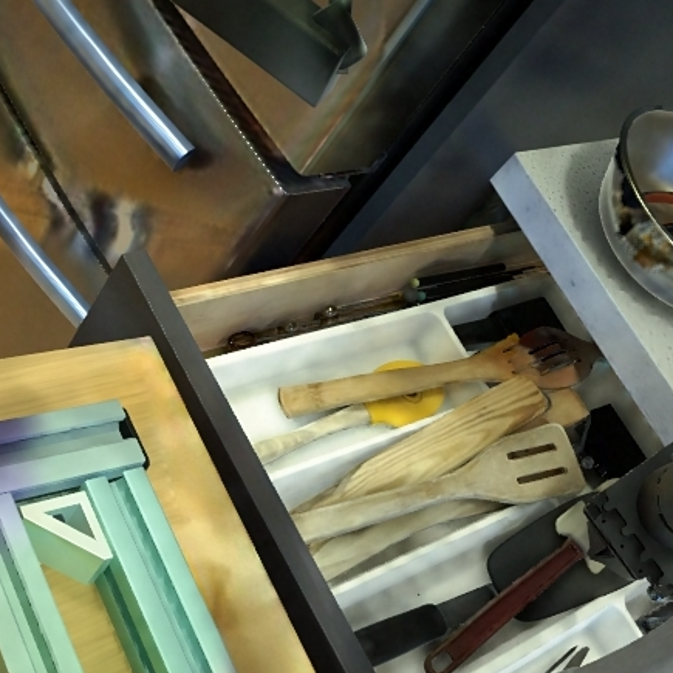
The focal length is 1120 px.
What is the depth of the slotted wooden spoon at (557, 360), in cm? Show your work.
True size ≈ 6.5 cm
Opposite edges: (521, 337), (585, 378)
Size in the image = √((585 - 521)² + (378 - 337)²) = 76 px
Distance from the camera = focal length × true size / size in the image = 1120 × 6.5 / 76 = 95.8 cm
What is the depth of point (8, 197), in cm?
113.5
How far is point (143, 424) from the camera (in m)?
0.65
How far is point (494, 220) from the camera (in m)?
1.03
